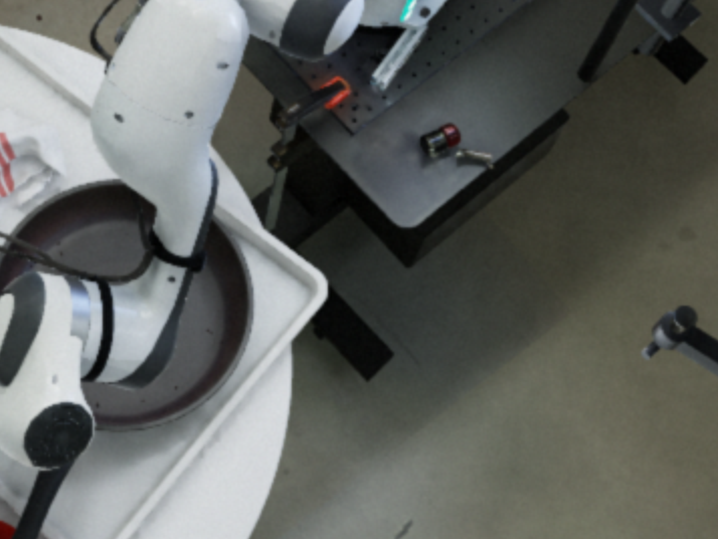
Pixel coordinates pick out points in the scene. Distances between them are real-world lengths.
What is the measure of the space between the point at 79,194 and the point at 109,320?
416 mm

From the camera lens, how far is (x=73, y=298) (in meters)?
1.436

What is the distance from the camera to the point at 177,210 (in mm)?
1407

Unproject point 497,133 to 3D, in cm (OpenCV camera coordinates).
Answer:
(17.3, -17.0, 190.5)

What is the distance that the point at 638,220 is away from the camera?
9.208ft

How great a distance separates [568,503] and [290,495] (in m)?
0.467

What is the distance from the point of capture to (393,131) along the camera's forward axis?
1.885 m

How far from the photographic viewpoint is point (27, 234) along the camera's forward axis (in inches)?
71.46

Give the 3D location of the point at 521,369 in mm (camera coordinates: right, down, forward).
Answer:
(282, 171, 2674)

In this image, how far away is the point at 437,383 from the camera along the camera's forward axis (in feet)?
8.674

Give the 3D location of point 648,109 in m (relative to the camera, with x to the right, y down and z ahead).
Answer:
(0.547, -0.303, 2.893)

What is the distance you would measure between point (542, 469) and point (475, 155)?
898 mm

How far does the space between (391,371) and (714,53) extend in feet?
3.027

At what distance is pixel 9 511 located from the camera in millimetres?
1742

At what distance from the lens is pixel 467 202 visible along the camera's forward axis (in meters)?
2.468

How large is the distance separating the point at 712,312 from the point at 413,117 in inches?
41.94

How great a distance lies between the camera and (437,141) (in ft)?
6.091
